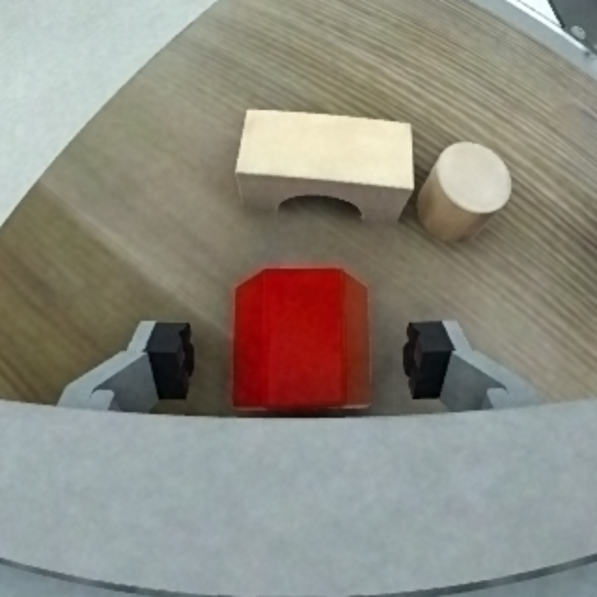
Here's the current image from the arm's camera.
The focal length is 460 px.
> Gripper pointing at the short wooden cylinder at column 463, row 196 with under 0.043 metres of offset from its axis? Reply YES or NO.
NO.
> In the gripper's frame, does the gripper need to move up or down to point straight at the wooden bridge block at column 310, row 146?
Up.
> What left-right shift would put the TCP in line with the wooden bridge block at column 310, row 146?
Right 0.004 metres.
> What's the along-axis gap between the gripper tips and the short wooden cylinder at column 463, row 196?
0.029 metres.
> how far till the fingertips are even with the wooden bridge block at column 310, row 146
0.045 metres.
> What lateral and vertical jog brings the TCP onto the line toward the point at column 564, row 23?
Right 0.169 metres / up 0.117 metres.
